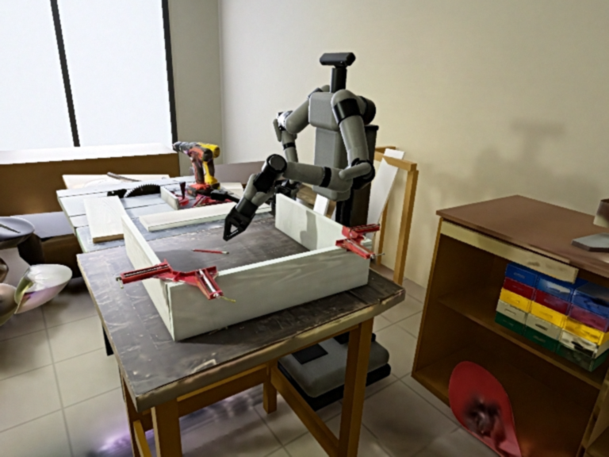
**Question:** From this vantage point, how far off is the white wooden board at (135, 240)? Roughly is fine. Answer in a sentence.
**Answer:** I'd say 3 ft.

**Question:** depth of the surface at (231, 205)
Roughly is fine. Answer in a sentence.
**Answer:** The camera is 5 ft from the surface at (231, 205).

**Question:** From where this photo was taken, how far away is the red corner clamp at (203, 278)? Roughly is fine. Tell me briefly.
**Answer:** Roughly 3 ft from the viewpoint.

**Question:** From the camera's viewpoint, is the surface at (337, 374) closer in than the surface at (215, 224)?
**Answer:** no

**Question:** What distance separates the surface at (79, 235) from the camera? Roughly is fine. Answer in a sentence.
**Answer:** It's about 4 ft away.

